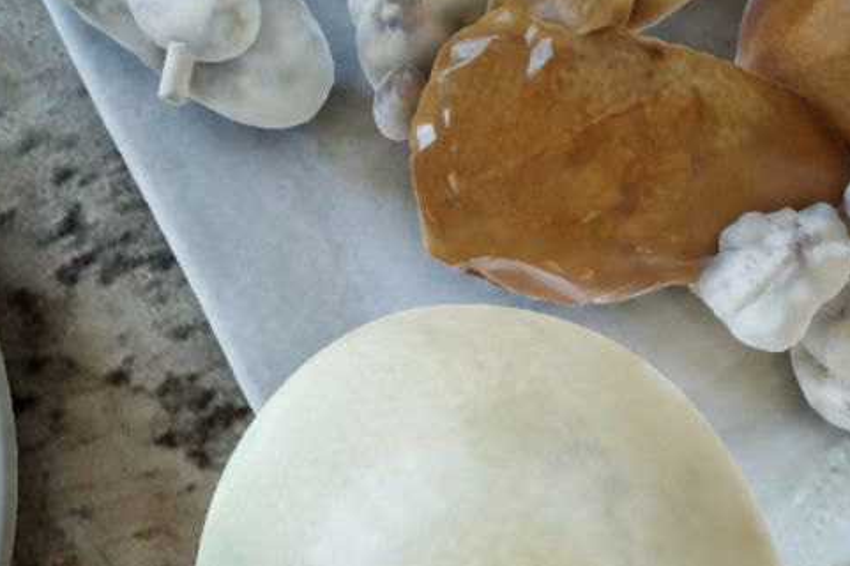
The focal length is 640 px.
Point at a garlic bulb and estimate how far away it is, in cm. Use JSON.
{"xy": [753, 290], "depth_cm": 15.3}
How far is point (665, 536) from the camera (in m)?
0.064
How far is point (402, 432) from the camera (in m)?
0.071
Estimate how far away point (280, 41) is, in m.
0.157
